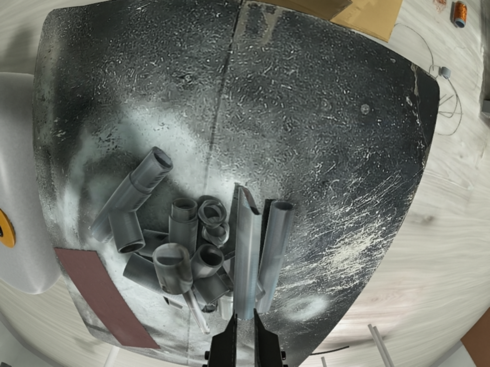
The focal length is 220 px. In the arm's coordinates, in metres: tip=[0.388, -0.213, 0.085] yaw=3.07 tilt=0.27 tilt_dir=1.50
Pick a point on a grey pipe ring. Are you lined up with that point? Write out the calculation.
Grey pipe ring: pixel (218, 239)
Where the gripper would land: (245, 268)
Offset right in the image ≈ -0.026 m
Offset up in the image ≈ 0.003 m
Image right, in the arm's axes = (cos(yaw), sin(yaw)) = (cos(3.07), sin(3.07)) = (-0.997, 0.072)
Image up, in the arm's axes = (-sin(yaw), cos(yaw)) = (-0.072, -0.997)
Move = offset right × image right + offset up × image up = -0.026 × (-0.997, 0.072) + 0.003 × (-0.072, -0.997) = (0.026, -0.005) m
Target = tip + move = (0.388, -0.213) + (0.026, -0.005) = (0.414, -0.218) m
Distance to move = √(0.026² + (-0.005)²) = 0.026 m
Lined up (within 0.02 m)? 0.026 ≥ 0.02, so no
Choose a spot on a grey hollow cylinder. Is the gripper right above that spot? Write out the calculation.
Grey hollow cylinder: pixel (172, 280)
Where the gripper would land: (245, 268)
Offset right in the image ≈ -0.061 m
Offset up in the image ≈ -0.004 m
Image right, in the arm's axes = (cos(yaw), sin(yaw)) = (cos(3.07), sin(3.07)) = (-0.997, 0.072)
Image up, in the arm's axes = (-sin(yaw), cos(yaw)) = (-0.072, -0.997)
Move = offset right × image right + offset up × image up = -0.061 × (-0.997, 0.072) + (-0.004) × (-0.072, -0.997) = (0.061, 0.000) m
Target = tip + move = (0.388, -0.213) + (0.061, 0.000) = (0.449, -0.213) m
Distance to move = √(0.061² + 0.000²) = 0.061 m
Lined up (within 0.02 m)? 0.061 ≥ 0.02, so no
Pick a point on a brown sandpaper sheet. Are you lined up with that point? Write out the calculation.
Brown sandpaper sheet: pixel (112, 316)
Where the gripper would land: (245, 268)
Offset right in the image ≈ -0.226 m
Offset up in the image ≈ -0.183 m
Image right, in the arm's axes = (cos(yaw), sin(yaw)) = (cos(3.07), sin(3.07)) = (-0.997, 0.072)
Image up, in the arm's axes = (-sin(yaw), cos(yaw)) = (-0.072, -0.997)
Move = offset right × image right + offset up × image up = -0.226 × (-0.997, 0.072) + (-0.183) × (-0.072, -0.997) = (0.238, 0.166) m
Target = tip + move = (0.388, -0.213) + (0.238, 0.166) = (0.626, -0.047) m
Distance to move = √(0.238² + 0.166²) = 0.290 m
Lined up (within 0.02 m)? 0.290 ≥ 0.02, so no
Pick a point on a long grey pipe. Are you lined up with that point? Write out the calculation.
Long grey pipe: pixel (246, 310)
Where the gripper would land: (245, 268)
Offset right in the image ≈ 0.001 m
Offset up in the image ≈ -0.040 m
Image right, in the arm's axes = (cos(yaw), sin(yaw)) = (cos(3.07), sin(3.07)) = (-0.997, 0.072)
Image up, in the arm's axes = (-sin(yaw), cos(yaw)) = (-0.072, -0.997)
Move = offset right × image right + offset up × image up = 0.001 × (-0.997, 0.072) + (-0.040) × (-0.072, -0.997) = (0.002, 0.040) m
Target = tip + move = (0.388, -0.213) + (0.002, 0.040) = (0.390, -0.173) m
Distance to move = √(0.002² + 0.040²) = 0.040 m
Lined up (within 0.02 m)? 0.040 ≥ 0.02, so no
